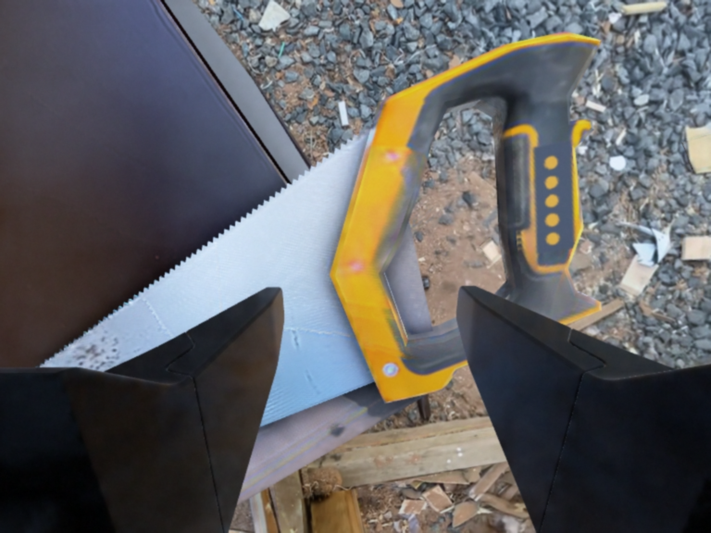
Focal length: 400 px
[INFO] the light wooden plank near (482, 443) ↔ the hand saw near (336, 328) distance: 65 centimetres
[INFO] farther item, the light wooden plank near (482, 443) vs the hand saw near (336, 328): The light wooden plank
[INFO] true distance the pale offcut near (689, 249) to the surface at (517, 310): 97 centimetres
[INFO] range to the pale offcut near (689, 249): 81 centimetres
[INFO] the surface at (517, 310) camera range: 9 centimetres
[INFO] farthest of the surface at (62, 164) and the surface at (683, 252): The surface at (683, 252)
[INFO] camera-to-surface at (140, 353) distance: 23 centimetres
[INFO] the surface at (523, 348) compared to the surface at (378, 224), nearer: The surface at (523, 348)
